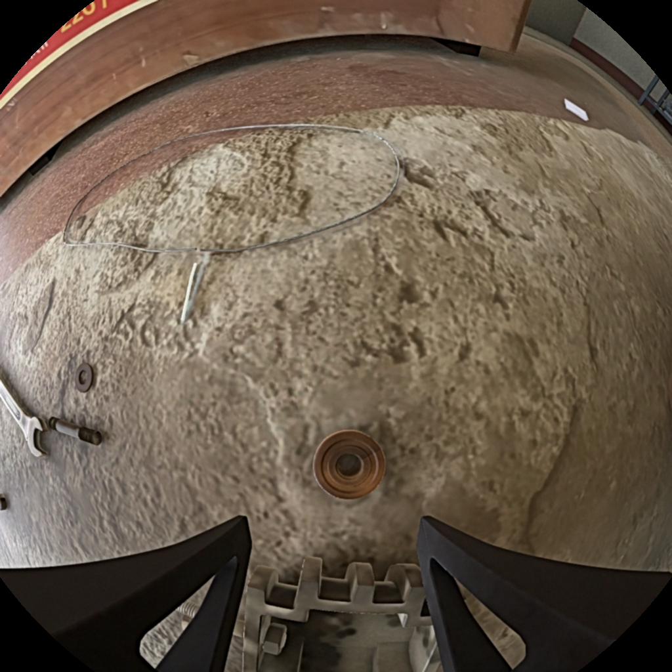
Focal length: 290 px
Q: Depth reading at the stud bolt at (x=62, y=424)?
[A] 13.5 cm
[B] 6.8 cm
A: A
Q: Along the viewing direction, how far away is the silver combination wrench at (x=31, y=434)?
[A] 13.2 cm
[B] 23.7 cm
A: A
Q: What's the camera depth reading for the spot at pixel (x=271, y=638)?
[A] 7.6 cm
[B] 13.1 cm
[C] 4.4 cm
A: A
Q: camera distance: the spot at pixel (x=443, y=621) less than the spot at pixel (x=262, y=613)?
[A] Yes
[B] No
A: A
